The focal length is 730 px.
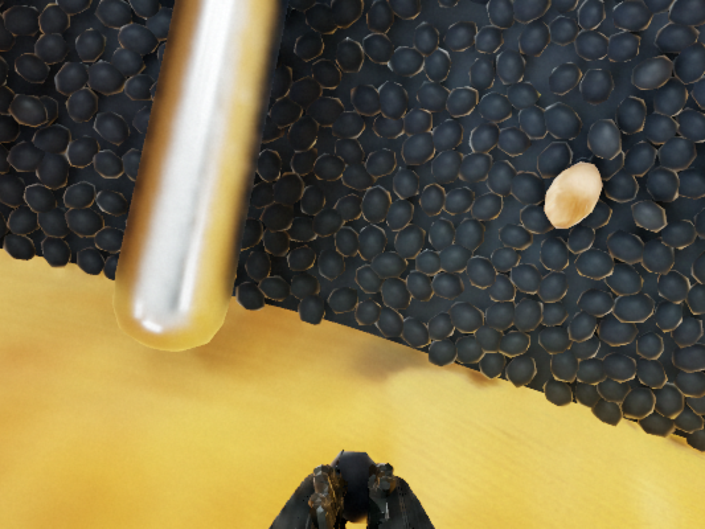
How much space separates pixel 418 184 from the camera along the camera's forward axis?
0.192 meters

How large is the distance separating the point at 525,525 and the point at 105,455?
87 mm

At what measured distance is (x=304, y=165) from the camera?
0.633ft

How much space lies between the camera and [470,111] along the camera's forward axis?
18.6cm

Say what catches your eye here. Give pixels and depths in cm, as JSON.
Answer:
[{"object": "tan oval bean", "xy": [586, 181], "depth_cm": 16.9}, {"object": "silver metal scoop", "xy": [209, 167], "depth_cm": 13.9}]

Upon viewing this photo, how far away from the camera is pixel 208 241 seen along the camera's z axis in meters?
0.141

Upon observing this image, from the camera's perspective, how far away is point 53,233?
0.624 feet

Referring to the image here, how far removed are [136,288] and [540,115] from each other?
0.104 m

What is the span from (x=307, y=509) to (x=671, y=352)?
0.138m

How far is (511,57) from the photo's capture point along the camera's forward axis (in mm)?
177

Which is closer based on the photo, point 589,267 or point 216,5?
point 216,5

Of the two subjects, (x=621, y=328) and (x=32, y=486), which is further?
(x=621, y=328)

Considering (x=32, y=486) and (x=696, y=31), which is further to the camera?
(x=696, y=31)

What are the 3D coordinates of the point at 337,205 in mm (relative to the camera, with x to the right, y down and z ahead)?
(-4, -16, 195)

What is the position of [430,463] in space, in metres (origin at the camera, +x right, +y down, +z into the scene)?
(0.018, 0.045, 0.163)

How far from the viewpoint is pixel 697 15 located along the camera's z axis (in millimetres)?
162

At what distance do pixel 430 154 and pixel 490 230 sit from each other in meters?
0.026

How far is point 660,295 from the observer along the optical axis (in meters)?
0.180
